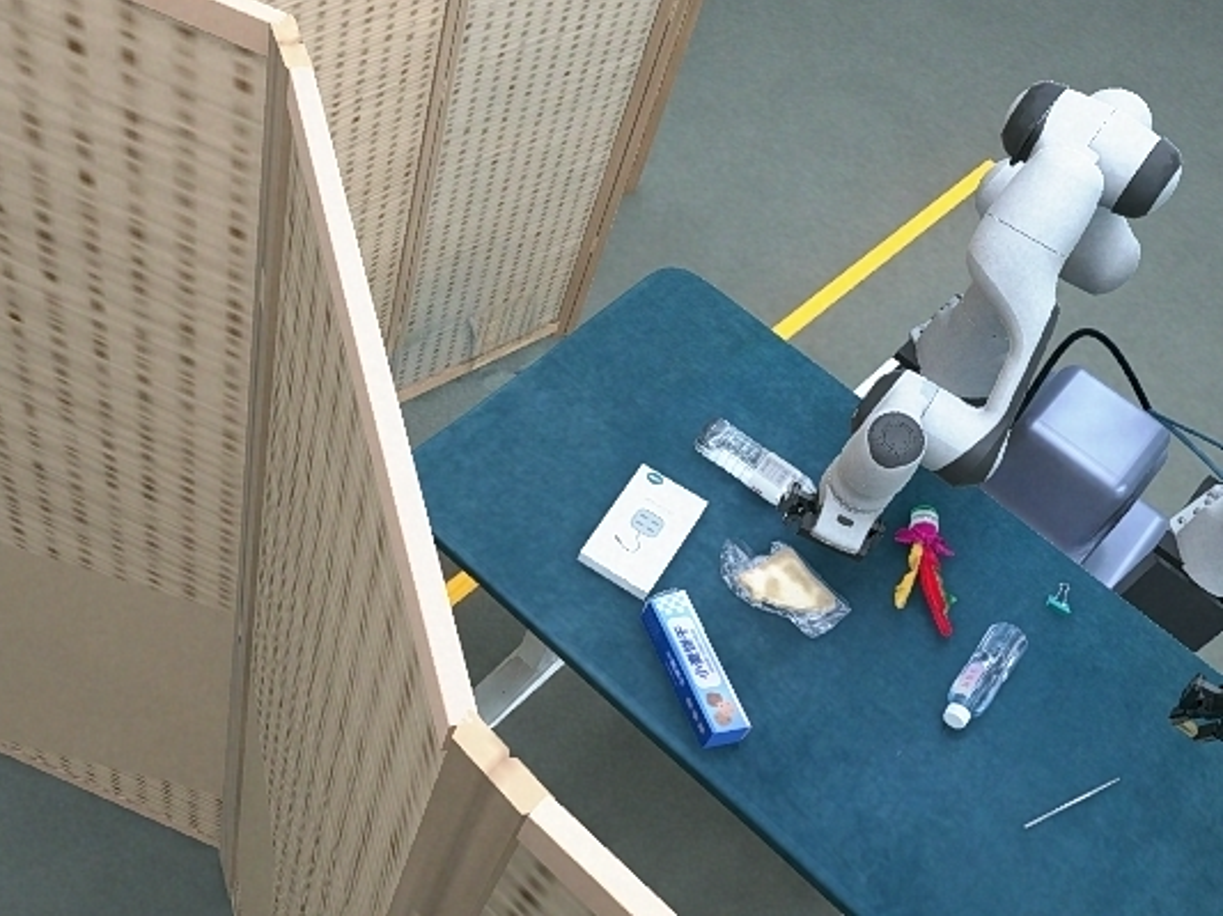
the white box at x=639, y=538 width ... 0.4 ft
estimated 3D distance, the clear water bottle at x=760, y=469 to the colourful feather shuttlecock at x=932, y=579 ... 1.0 ft
